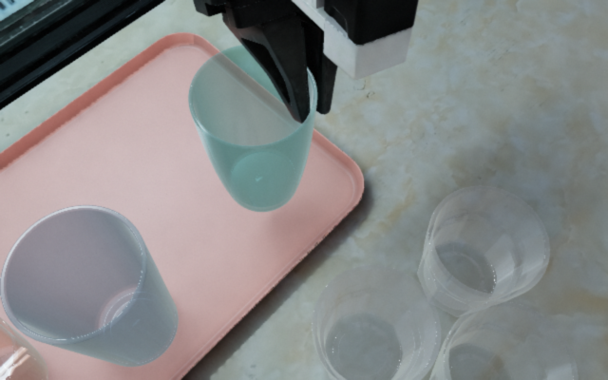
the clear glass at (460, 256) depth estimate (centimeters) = 47
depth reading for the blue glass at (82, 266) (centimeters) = 39
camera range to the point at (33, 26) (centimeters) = 58
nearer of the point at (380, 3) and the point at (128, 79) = point at (380, 3)
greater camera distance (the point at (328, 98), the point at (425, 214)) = point at (425, 214)
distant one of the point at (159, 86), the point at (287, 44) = point at (159, 86)
